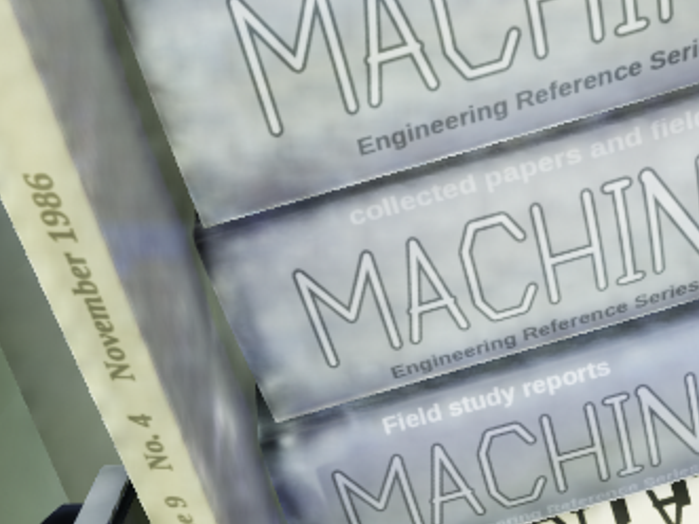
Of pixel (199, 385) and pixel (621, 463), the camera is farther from pixel (621, 463).
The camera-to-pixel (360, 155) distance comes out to 14.9 cm.
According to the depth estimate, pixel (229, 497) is 14.9 cm from the camera.
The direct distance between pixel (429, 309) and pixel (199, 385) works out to 4.0 cm.
